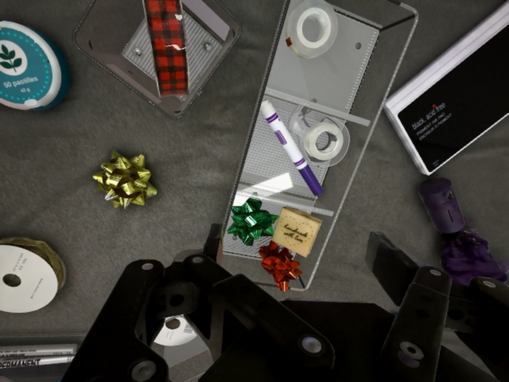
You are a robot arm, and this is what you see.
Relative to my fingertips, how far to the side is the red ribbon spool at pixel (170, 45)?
Measured left/right from the fingertips, the red ribbon spool at pixel (170, 45) sits 3.4 inches left.

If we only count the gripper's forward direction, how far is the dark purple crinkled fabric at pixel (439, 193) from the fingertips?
To be level with the dark purple crinkled fabric at pixel (439, 193), the gripper must still advance 6.9 inches.

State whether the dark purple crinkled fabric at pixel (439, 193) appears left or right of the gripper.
Aligning the TCP with the dark purple crinkled fabric at pixel (439, 193) requires a shift to the right.

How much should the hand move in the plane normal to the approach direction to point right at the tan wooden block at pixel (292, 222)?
The sideways and vertical offset from the gripper's axis to the tan wooden block at pixel (292, 222) is 1.1 inches right and 2.5 inches down.

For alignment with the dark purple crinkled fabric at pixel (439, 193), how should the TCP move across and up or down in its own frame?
The sideways and vertical offset from the gripper's axis to the dark purple crinkled fabric at pixel (439, 193) is 8.7 inches right and 1.2 inches down.

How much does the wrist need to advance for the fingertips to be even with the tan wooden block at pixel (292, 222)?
The approach-axis offset between the TCP and the tan wooden block at pixel (292, 222) is 6.3 inches.

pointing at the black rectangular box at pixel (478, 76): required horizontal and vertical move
Centering the claw on the black rectangular box at pixel (478, 76) means moving it 10.0 inches right and 4.4 inches up.

